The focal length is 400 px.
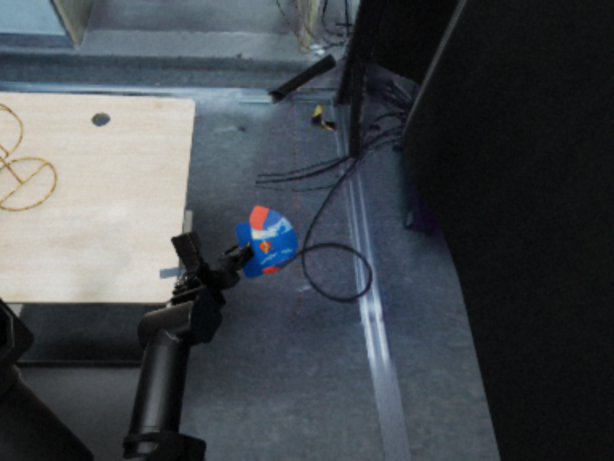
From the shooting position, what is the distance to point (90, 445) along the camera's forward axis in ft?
3.353

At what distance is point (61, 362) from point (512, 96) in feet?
5.043

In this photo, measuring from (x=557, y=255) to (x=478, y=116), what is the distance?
1.688 ft

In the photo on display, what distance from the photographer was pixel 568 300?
3.665 ft

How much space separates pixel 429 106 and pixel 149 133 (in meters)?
1.118

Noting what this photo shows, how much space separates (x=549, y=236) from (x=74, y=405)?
1385 mm

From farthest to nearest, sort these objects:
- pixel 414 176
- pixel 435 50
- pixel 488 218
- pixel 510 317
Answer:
pixel 435 50 > pixel 414 176 > pixel 488 218 > pixel 510 317

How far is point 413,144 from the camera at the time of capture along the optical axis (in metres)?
1.827

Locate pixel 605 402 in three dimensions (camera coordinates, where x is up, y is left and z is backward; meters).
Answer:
(-0.401, -0.691, -1.003)

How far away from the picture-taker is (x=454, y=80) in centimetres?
147.2

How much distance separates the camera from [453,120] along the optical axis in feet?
4.919

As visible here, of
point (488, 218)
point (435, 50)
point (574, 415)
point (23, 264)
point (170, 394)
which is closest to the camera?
point (170, 394)

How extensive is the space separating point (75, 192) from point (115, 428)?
24.94 inches

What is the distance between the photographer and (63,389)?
3.518ft

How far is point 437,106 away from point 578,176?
0.641m

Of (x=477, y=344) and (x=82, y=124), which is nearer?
(x=82, y=124)

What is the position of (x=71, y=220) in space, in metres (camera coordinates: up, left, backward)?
(0.025, 0.558, -0.913)

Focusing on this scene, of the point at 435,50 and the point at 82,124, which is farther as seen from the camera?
the point at 435,50

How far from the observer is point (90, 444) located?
1.024 m

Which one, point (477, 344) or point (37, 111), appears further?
point (477, 344)

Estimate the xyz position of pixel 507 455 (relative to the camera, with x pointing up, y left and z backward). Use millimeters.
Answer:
(-716, -634, -1345)

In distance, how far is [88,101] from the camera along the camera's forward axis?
1080 millimetres

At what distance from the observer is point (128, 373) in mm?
1114
